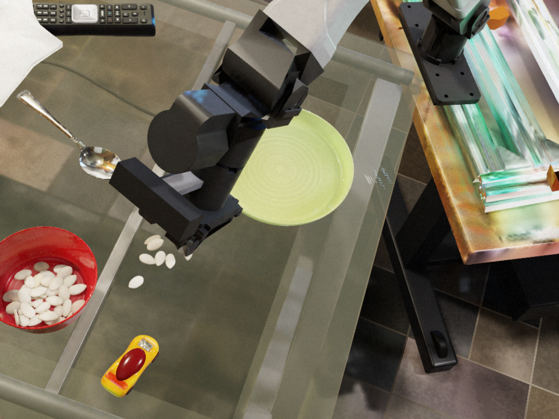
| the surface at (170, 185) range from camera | 63.7 centimetres |
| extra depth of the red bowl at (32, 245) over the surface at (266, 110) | 10.4 centimetres |
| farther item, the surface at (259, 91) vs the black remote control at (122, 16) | The black remote control at (122, 16) |
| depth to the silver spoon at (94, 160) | 85.3 centimetres |
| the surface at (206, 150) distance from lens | 59.8 centimetres |
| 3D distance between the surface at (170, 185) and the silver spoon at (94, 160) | 25.5 centimetres |
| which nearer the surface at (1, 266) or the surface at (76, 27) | The surface at (1, 266) |
